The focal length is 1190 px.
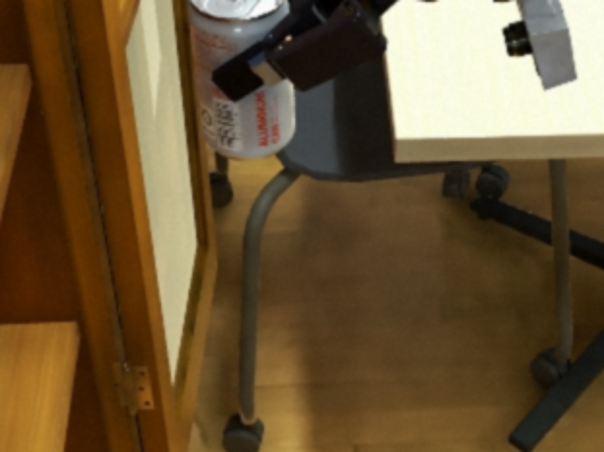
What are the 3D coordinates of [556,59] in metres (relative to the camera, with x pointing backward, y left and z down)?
(-0.642, -0.139, -0.091)

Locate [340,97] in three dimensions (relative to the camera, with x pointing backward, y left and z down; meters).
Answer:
(-1.627, -0.053, -0.175)

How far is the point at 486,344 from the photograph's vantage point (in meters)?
1.817

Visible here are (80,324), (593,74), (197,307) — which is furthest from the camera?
(197,307)

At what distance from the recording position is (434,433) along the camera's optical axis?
1691mm

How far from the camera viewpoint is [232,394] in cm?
175.8

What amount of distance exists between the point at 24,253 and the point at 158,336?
180 millimetres

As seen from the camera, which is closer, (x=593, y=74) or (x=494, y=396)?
(x=593, y=74)

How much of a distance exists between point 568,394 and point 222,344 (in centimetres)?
52.8

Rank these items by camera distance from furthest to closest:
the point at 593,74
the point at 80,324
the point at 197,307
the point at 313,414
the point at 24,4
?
the point at 313,414 > the point at 197,307 > the point at 80,324 > the point at 593,74 > the point at 24,4

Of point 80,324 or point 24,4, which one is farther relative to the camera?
point 80,324

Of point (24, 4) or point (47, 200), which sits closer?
point (24, 4)

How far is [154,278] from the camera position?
1.249m

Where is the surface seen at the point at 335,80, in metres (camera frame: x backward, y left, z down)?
(-1.660, -0.046, -0.203)

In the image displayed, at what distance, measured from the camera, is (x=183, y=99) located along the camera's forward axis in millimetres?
1503

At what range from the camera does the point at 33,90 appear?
3.452 ft

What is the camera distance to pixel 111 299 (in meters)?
1.260

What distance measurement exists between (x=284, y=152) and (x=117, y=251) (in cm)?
35.6

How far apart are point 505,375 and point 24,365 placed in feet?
2.683

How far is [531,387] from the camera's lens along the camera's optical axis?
1.749m

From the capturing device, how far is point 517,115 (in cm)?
107.6

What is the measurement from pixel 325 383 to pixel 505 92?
0.771m

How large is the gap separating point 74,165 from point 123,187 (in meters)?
0.047
